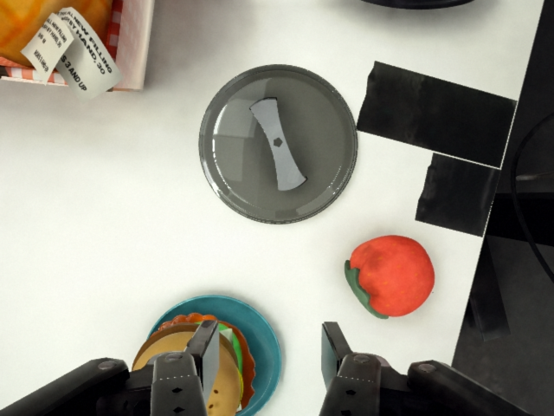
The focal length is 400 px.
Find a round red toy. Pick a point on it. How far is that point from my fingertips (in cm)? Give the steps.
Where the fingertips would meet: at (269, 342), depth ≈ 17.0 cm
Round red toy: at (380, 267), depth ≈ 24.2 cm
Forward = object depth − fingertip depth = 24.2 − 17.0 = 7.2 cm
Right of the fingertips ≈ 6.6 cm
Down from the fingertips ≈ -2.1 cm
Total distance = √(forward² + right² + down²) = √(7.2² + 6.6² + (-2.1)²) = 10.0 cm
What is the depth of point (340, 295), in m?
0.287
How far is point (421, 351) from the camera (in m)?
0.289
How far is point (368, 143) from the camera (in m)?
0.285
